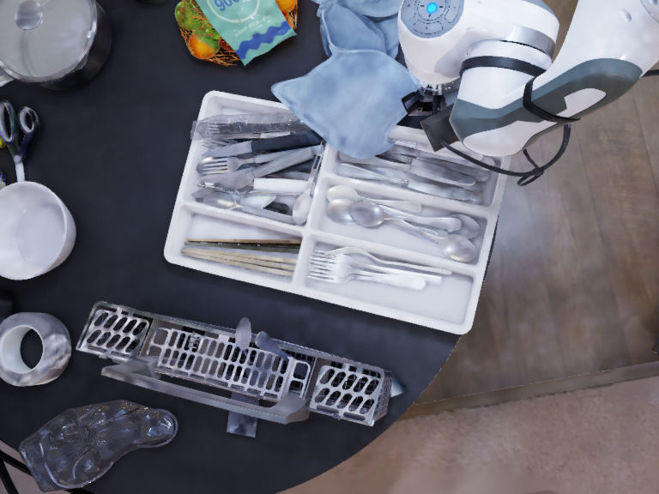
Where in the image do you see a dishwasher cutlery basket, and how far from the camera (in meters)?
(161, 338), 1.143 meters

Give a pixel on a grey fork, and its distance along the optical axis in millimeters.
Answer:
(237, 162), 1210 millimeters

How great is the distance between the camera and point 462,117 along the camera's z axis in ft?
2.715

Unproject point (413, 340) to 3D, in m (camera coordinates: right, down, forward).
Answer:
(0.129, 0.145, 1.151)

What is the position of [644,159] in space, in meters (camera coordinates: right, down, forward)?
(0.765, -0.213, 1.808)

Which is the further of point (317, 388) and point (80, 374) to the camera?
point (80, 374)

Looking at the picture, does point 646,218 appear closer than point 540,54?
No

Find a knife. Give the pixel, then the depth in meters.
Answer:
(446, 173), 1.152 meters

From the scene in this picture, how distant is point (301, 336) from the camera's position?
1.187m

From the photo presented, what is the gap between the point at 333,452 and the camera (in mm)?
1157

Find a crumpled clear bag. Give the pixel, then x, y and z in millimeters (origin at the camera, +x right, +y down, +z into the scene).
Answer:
(72, 455), at (-417, 339, 1209)

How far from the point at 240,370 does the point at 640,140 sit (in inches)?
46.77

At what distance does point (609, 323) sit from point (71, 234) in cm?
124.4

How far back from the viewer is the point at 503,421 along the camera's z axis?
5.915 ft

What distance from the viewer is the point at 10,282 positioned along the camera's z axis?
4.278ft

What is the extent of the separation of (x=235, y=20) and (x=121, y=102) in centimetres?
26.0

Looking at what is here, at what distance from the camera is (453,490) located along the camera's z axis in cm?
180.9

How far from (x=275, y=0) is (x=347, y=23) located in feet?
0.421

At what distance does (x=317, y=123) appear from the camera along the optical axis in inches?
45.77

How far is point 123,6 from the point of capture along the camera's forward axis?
1318 mm

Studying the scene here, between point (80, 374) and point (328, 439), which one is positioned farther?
point (80, 374)
